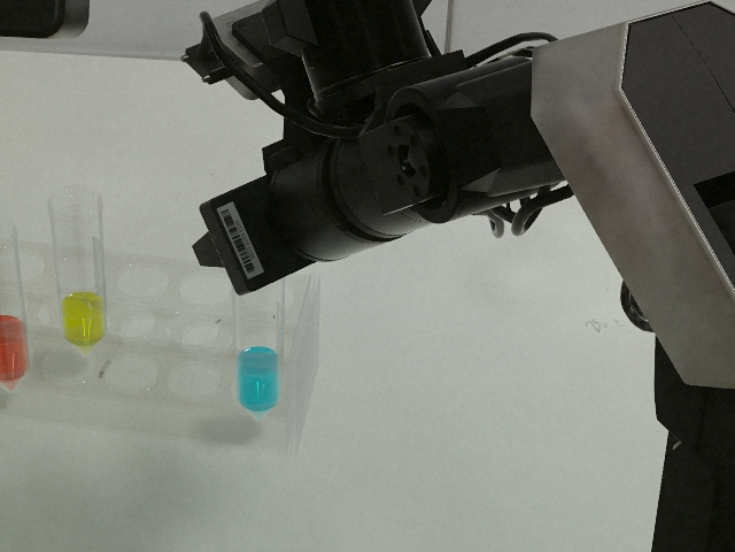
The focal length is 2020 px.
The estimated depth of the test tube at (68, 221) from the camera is 1.13 metres.
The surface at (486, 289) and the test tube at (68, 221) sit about 0.29 metres from each other.
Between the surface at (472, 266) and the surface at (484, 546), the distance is 0.24 metres.
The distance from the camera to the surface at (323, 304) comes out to 1.27 metres.
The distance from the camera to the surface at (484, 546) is 1.11 metres.
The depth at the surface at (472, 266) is 1.30 metres.
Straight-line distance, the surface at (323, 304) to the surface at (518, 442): 0.17 metres.
